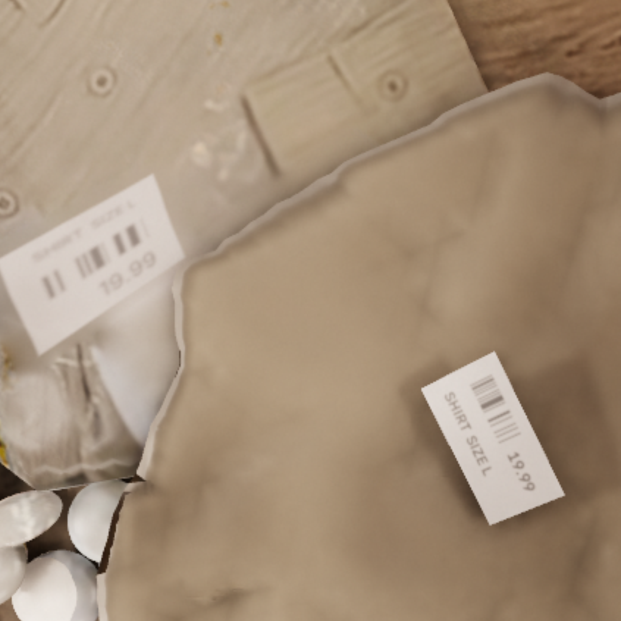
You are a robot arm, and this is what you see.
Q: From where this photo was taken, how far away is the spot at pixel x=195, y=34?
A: ~35.3 centimetres
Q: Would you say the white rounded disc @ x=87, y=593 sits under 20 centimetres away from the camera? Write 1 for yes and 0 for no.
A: 0
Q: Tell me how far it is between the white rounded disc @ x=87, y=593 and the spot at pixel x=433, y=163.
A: ~26.1 centimetres
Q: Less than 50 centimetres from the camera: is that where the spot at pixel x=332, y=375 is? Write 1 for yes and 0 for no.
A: 1
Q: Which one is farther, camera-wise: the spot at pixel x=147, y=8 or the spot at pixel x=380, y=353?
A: the spot at pixel x=147, y=8
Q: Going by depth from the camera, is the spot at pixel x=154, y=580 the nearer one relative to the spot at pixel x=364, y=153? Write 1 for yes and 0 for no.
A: 1
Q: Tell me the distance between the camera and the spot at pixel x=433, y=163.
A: ~32.7 centimetres
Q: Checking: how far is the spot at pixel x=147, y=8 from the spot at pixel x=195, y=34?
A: ~2.6 centimetres
